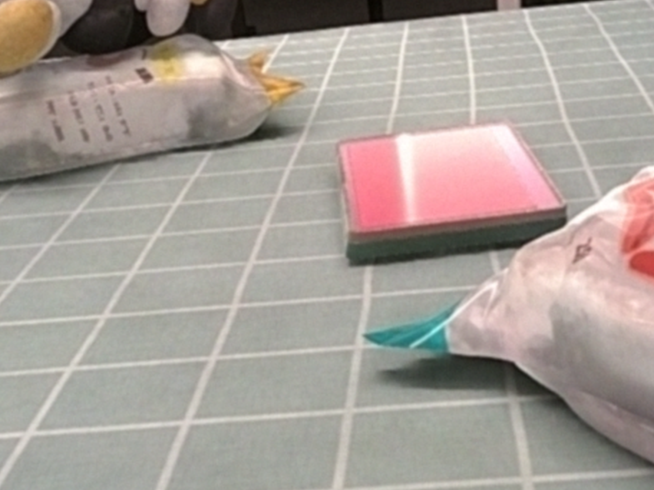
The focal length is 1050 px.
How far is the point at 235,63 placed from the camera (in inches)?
24.47

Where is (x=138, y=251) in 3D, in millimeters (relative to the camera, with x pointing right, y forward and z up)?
(-77, 438, -3)

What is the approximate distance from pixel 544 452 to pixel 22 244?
0.903 feet

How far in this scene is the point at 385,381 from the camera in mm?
313

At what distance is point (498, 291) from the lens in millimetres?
304

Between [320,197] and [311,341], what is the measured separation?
0.458ft

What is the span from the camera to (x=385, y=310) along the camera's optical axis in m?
0.358

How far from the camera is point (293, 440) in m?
0.290

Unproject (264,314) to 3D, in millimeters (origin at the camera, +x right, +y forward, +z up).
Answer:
(-21, 367, -24)

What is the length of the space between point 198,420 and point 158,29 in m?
0.310

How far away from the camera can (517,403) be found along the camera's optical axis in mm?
292

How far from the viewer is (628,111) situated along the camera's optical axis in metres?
0.537

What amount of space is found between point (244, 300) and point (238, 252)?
4.6 centimetres

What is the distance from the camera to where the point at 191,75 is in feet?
1.821

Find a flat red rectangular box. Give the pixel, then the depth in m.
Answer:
[436, 202], 0.410 m
